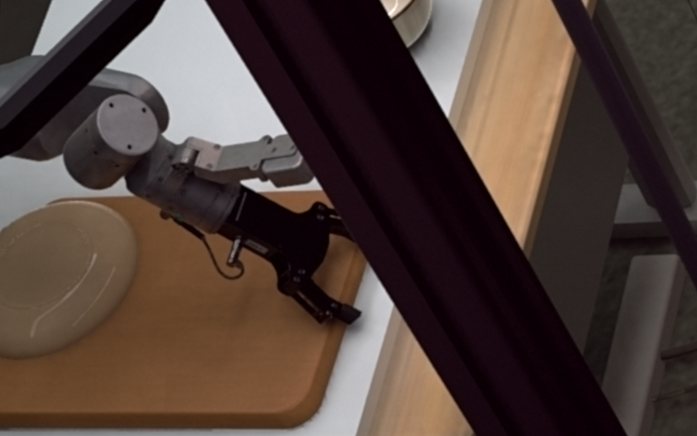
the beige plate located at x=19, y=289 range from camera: 3.30m
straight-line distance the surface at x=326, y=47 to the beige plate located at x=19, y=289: 1.81m
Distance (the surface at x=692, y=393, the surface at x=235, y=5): 2.37m
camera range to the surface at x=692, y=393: 3.82m
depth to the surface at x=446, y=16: 3.36m
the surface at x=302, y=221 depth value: 3.16m
